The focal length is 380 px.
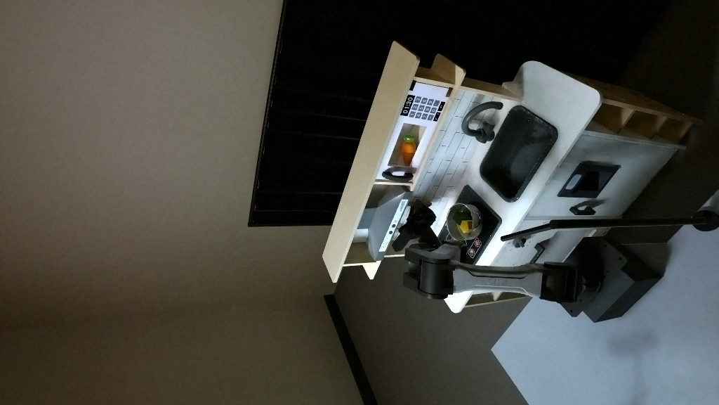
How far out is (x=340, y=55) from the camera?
5.354 ft

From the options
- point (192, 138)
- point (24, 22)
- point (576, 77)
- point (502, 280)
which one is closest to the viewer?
point (502, 280)

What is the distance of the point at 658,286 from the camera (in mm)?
866

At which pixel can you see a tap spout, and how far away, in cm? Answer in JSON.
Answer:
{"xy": [470, 133], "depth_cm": 110.9}

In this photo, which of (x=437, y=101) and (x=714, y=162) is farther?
(x=714, y=162)

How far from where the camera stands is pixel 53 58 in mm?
1698

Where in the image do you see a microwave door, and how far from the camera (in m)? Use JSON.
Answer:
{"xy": [419, 132], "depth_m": 0.982}

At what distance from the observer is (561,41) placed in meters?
1.55

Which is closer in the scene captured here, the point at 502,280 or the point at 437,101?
the point at 502,280

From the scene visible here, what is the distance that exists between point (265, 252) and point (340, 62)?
5.636 ft

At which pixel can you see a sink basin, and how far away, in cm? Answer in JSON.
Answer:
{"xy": [510, 180], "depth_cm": 116.4}

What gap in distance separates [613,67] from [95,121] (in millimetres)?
2311

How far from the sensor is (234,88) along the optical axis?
6.793 feet

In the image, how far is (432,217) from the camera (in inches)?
46.51

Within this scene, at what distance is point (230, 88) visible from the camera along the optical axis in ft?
6.76

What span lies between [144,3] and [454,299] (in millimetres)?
1813

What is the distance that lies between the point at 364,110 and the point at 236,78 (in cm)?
73.9

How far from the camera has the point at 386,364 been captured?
107.10 inches

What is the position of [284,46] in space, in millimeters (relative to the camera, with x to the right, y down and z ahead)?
(-302, -625, 1524)

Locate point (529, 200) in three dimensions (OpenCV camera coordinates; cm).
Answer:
(46.4, -0.7, 103.7)
